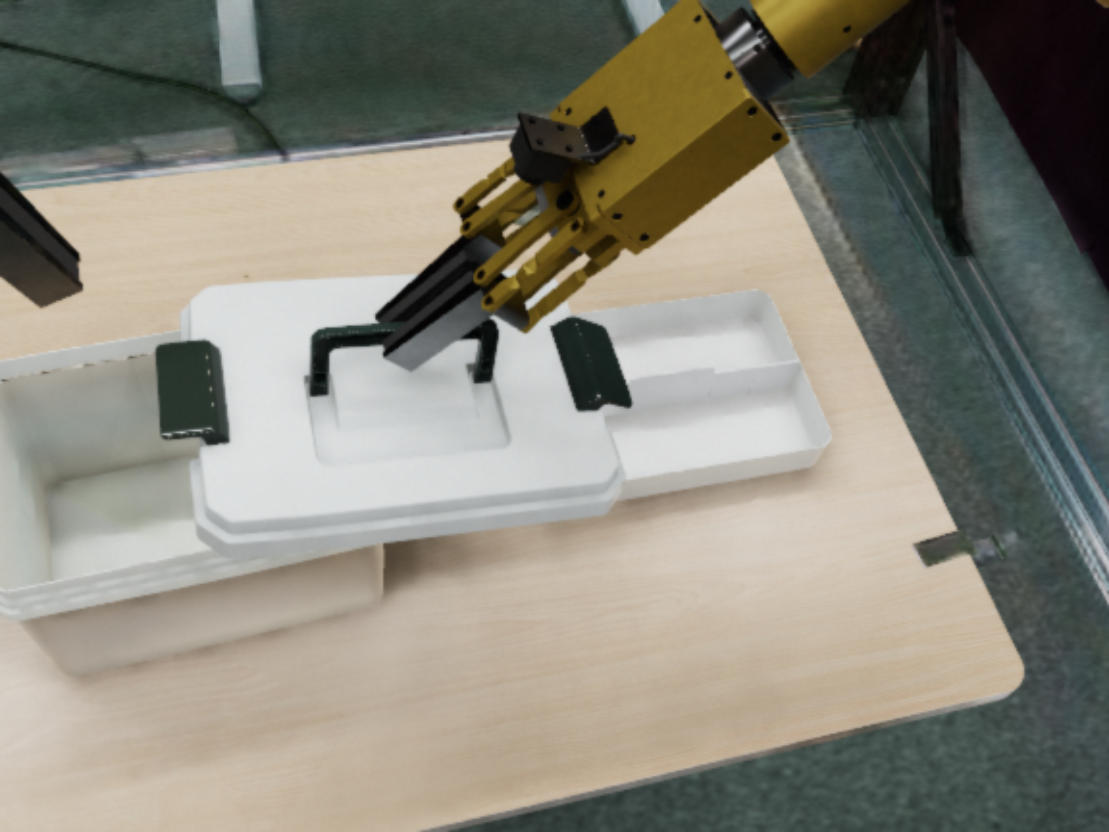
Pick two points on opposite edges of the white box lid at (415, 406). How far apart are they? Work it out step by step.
Real size ≈ 26.4 cm
Opposite edges: (160, 427), (629, 389)
Size in the image = sqrt((629 - 160)^2 + (427 - 389)^2) = 471 px
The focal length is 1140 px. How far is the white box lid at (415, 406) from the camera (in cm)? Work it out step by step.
Distance = focal length * real size / size in the image = 1140 * 26.4 / 471 = 63.9 cm
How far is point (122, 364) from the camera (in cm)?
73.9
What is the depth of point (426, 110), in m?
2.008
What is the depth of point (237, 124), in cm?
193.9
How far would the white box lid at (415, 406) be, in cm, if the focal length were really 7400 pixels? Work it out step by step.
Distance = focal length * real size / size in the image = 7400 * 26.4 / 471 = 414.8 cm
